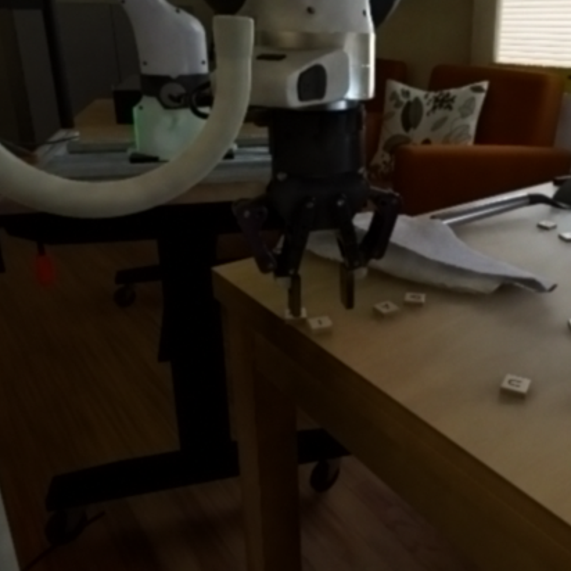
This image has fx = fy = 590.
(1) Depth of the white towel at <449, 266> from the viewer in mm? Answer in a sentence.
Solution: In camera coordinates, the white towel at <449, 266> has a depth of 613 millimetres.
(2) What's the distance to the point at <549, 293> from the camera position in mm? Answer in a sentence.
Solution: From where the picture was taken, the point at <549, 293> is about 568 millimetres away.
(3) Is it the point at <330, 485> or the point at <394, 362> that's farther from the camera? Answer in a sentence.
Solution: Out of the point at <330, 485> and the point at <394, 362>, the one further from the camera is the point at <330, 485>.
